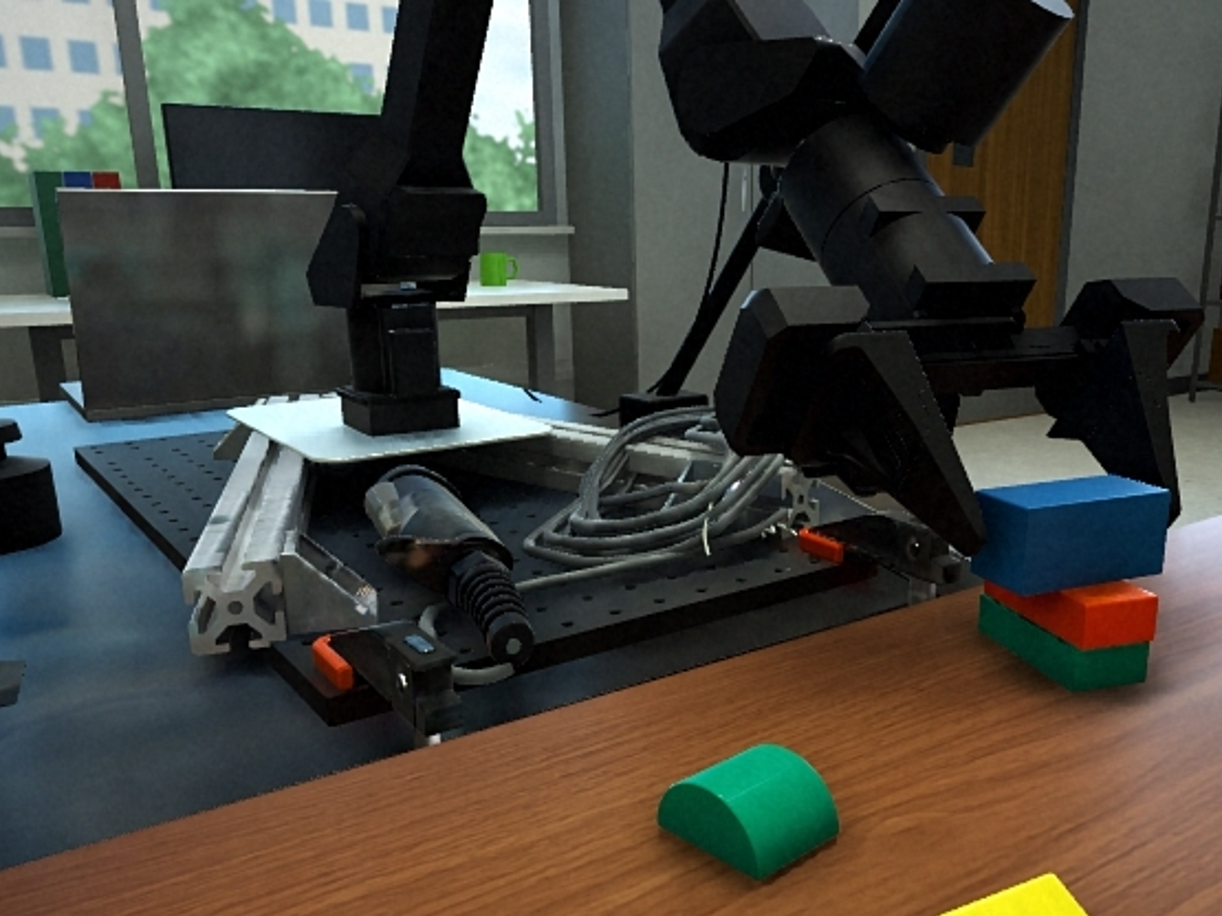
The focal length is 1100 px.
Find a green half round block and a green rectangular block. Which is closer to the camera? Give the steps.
Green half round block: pixel (787, 811), depth: about 25.8 cm
Green rectangular block: pixel (1084, 677), depth: about 35.0 cm
Compare the depths: 25.8 < 35.0
Answer: green half round block
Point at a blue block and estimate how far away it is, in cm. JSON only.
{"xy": [1046, 525], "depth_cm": 34.5}
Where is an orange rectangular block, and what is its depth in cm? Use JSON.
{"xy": [1113, 602], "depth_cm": 34.5}
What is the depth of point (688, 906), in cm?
24.2
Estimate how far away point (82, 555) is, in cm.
64.7
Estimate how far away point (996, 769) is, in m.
0.30
